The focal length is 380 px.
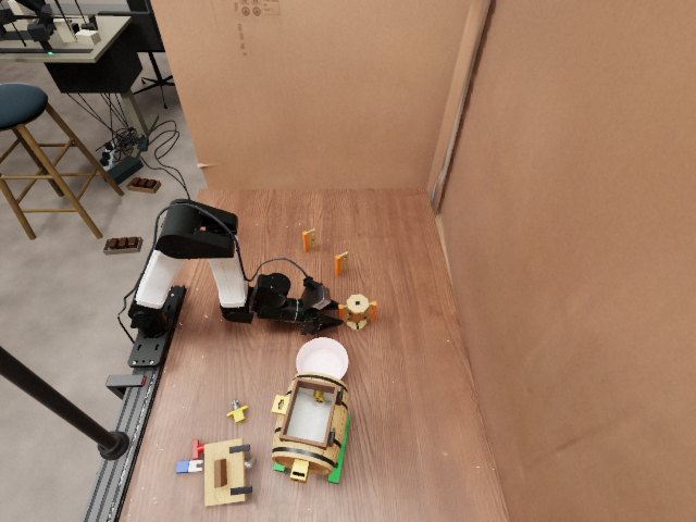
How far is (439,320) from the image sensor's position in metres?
1.01

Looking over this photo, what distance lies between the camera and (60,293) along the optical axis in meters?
1.93

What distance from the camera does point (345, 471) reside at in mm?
777

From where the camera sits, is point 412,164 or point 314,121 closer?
point 314,121

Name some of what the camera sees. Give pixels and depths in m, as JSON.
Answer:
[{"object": "churn", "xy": [301, 431], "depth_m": 0.758}, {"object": "dasher", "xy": [358, 310], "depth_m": 0.920}, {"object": "hatch lid", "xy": [222, 481], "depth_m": 0.719}]

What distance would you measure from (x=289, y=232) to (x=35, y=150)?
147.2 cm

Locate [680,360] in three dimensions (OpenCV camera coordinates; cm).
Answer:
(32.1, 9.6, 36.9)

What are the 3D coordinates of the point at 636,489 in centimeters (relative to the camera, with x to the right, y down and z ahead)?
(32.0, 25.4, 42.3)

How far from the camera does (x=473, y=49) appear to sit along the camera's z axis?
89.9 cm

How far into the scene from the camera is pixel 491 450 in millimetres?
808

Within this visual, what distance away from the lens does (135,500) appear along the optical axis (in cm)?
73.7

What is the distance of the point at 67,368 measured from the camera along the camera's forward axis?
66.15 inches

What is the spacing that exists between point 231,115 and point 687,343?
3.684 feet

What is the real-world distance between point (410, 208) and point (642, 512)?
3.240ft

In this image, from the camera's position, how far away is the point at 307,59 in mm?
1002

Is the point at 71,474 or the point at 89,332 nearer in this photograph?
the point at 71,474

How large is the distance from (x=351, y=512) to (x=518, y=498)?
0.31 m

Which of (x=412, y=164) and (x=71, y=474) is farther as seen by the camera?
(x=71, y=474)
